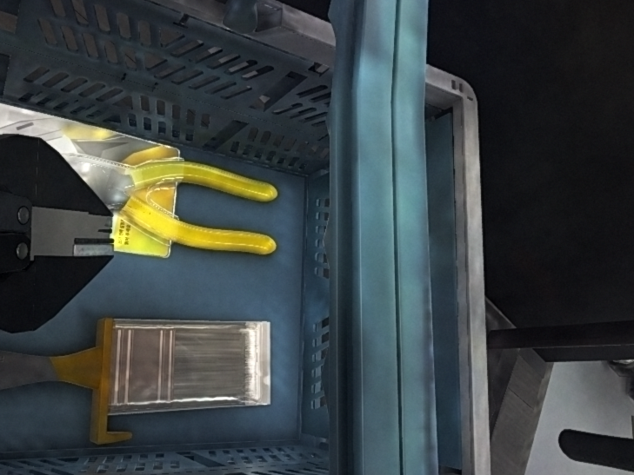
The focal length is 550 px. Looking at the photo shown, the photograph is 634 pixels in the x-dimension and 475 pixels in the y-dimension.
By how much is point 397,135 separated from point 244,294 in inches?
10.91

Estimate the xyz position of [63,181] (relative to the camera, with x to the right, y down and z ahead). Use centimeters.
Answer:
(-6.2, -1.4, 13.5)

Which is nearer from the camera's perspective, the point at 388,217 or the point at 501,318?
the point at 388,217

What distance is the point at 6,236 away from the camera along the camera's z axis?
115 mm

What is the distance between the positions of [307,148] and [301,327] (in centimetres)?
11.9

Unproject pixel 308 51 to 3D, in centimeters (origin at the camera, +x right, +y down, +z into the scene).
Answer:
(-0.4, -8.1, 24.1)

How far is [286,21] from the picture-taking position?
22.3cm

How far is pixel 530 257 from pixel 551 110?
0.447ft

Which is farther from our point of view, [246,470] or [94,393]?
[94,393]

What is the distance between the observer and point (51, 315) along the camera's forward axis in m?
0.132

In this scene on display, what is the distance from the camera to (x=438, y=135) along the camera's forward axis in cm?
28.5

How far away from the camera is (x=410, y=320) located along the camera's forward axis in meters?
0.084

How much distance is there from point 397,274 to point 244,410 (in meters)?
0.281

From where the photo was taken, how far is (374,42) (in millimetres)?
91

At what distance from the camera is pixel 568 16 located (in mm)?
265

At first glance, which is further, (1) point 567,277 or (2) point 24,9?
(1) point 567,277

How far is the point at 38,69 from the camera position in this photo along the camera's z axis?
31.8 cm
